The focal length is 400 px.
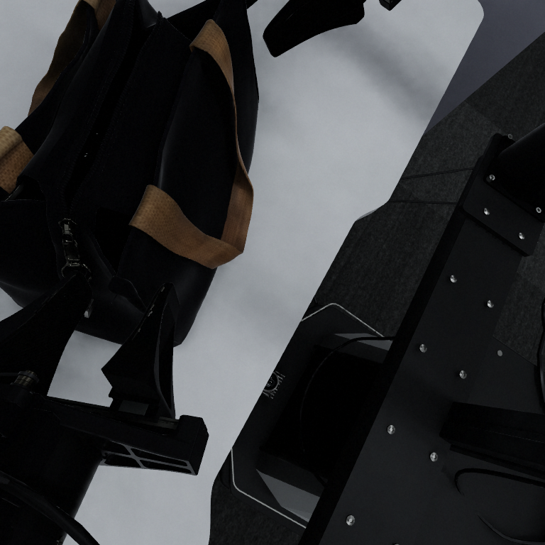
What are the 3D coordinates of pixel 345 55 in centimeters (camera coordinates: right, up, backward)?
(9.5, 28.3, -52.1)

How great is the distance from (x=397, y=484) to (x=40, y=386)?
13.07 inches

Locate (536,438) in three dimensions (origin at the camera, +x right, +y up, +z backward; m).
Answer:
(0.208, -0.131, -0.315)

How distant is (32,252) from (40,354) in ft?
0.23

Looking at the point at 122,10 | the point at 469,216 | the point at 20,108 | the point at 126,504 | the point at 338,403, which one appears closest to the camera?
the point at 122,10

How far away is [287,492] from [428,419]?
51.5 centimetres

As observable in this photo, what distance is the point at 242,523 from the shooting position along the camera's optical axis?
41.43 inches

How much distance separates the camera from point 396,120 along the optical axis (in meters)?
0.52

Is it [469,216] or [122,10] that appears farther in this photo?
[469,216]

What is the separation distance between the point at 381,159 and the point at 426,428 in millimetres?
316

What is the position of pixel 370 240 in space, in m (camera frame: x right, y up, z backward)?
(0.328, 0.105, -1.332)

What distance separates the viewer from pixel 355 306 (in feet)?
4.16

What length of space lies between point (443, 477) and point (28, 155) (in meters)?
0.47

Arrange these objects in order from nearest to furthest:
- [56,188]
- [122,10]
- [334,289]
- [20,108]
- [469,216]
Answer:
[56,188], [122,10], [20,108], [469,216], [334,289]

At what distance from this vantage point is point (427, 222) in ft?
4.61

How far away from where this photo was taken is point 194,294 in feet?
1.15

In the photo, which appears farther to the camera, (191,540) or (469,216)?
(469,216)

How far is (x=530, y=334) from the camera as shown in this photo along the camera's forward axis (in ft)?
4.65

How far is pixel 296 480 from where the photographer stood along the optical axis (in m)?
0.78

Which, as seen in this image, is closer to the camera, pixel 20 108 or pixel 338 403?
pixel 20 108

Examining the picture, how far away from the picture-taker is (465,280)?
45.6 centimetres

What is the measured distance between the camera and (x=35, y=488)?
0.485 feet

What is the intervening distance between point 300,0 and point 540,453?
1.213 ft
